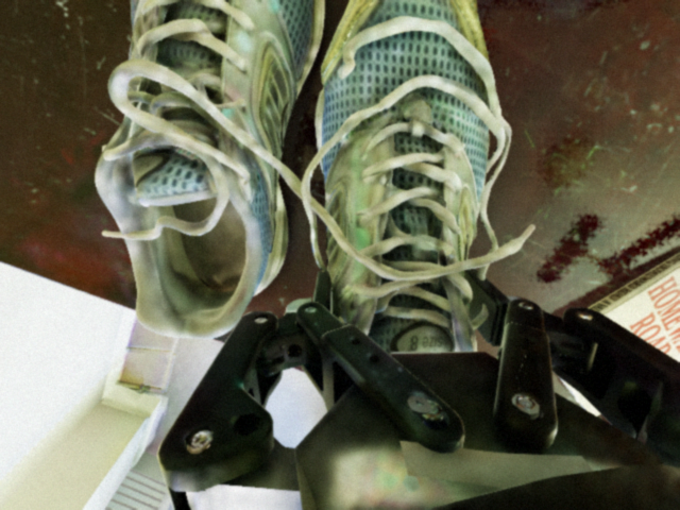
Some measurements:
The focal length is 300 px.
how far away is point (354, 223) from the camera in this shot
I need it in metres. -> 0.135 m
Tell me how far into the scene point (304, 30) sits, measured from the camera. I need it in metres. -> 0.160 m
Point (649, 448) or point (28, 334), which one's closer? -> point (649, 448)
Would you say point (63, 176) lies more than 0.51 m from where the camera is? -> no
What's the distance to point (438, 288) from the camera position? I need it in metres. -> 0.139 m
